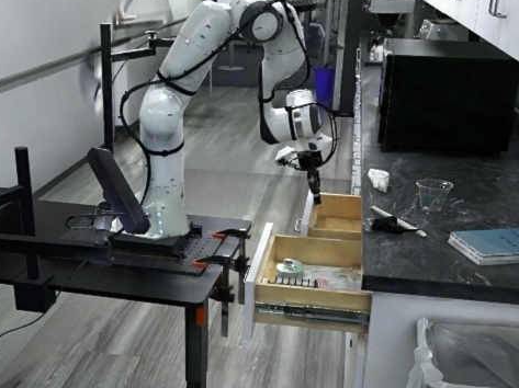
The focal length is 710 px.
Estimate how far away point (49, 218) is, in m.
2.233
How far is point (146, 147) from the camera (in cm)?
185.0
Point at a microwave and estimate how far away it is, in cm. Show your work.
Position in the image: (431, 93)
Edges: (379, 91), (516, 100)
Size in the image = sqrt((516 - 379)^2 + (100 - 91)^2) = 137 px
True size ≈ 46.7 cm
Depth = focal length * true size / size in the image = 710 * 46.7 / 137 = 242.0 cm
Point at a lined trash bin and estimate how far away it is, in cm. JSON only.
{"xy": [498, 353], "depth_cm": 158.5}
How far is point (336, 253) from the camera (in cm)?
199.1
